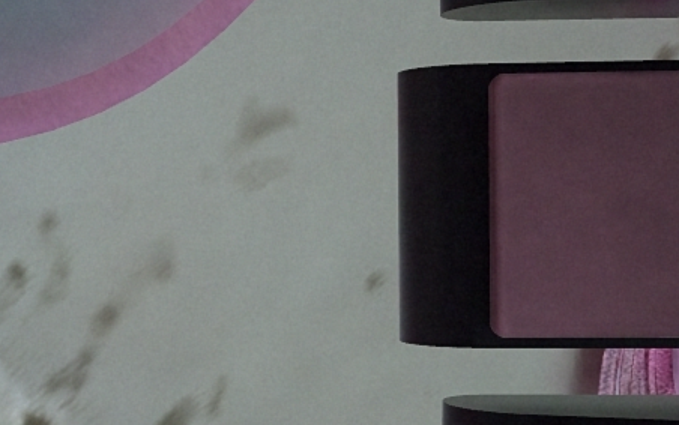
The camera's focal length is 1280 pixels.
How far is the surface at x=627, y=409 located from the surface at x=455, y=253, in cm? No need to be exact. 2 centimetres
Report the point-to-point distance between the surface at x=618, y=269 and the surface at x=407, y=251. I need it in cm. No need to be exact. 2 centimetres
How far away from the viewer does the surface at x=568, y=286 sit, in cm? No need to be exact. 12 centimetres
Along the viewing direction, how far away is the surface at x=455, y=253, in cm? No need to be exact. 12 centimetres
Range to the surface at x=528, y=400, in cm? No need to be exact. 13 centimetres
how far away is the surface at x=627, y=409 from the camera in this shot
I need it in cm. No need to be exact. 12 centimetres
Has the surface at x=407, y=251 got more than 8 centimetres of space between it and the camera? yes
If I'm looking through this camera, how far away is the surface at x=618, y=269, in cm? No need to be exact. 12 centimetres
